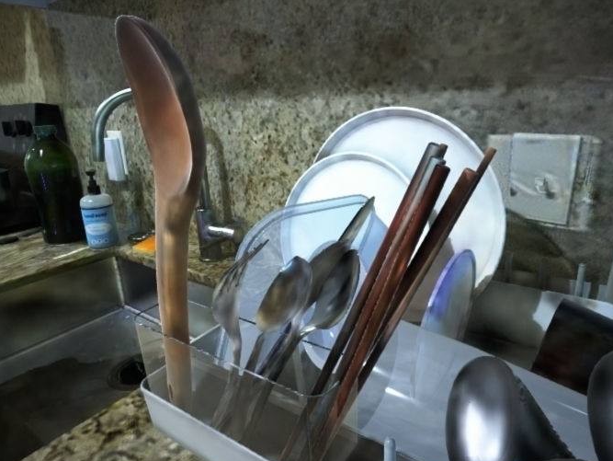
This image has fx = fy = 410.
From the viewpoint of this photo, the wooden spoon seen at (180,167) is 0.242 metres away.
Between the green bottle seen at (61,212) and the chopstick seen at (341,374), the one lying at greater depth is the green bottle.
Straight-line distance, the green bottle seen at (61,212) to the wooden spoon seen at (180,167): 0.930 metres.
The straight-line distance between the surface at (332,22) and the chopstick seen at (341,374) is 0.561 metres.
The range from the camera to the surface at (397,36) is 0.573 metres.
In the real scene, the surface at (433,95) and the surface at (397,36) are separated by 0.099 metres, point to point.
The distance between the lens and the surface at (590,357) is 0.282 metres.
